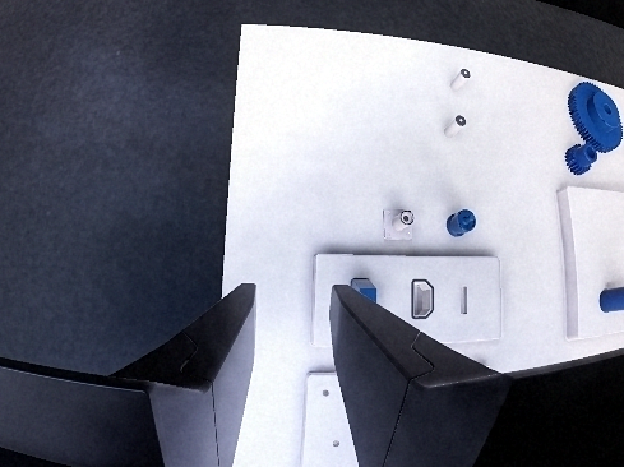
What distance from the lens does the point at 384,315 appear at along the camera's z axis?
0.279 ft

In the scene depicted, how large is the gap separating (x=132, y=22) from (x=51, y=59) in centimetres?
6.8

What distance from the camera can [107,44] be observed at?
0.247 meters

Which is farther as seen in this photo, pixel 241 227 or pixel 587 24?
pixel 587 24

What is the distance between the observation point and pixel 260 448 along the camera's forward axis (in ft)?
0.670

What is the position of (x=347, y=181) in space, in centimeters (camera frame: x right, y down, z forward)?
(2.2, -3.1, 24.2)

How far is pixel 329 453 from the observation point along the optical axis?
0.201 metres

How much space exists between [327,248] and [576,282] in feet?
0.574

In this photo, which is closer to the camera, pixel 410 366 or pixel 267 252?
pixel 410 366

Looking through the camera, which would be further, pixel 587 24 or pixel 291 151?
pixel 587 24

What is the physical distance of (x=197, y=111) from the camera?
0.245 m

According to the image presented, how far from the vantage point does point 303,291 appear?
0.739 ft

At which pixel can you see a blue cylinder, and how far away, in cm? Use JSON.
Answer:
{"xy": [614, 297], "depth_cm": 22.4}

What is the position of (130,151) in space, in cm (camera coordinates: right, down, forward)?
(-11.3, -5.1, 23.4)

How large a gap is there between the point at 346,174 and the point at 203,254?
9.7cm

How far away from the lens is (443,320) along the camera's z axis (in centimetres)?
22.4

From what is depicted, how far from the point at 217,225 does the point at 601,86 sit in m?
0.360

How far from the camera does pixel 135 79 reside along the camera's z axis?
9.61 inches
